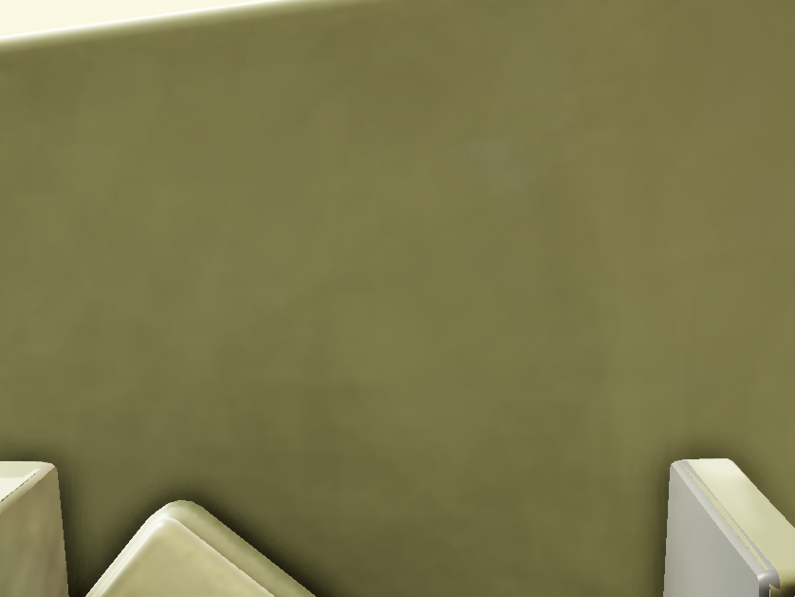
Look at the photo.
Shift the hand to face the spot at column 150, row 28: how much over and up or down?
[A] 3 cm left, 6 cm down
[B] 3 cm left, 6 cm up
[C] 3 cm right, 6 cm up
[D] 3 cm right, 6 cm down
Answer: B
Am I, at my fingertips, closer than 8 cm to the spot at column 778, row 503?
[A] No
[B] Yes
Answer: B
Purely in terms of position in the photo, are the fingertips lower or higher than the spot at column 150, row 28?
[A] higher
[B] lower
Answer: B
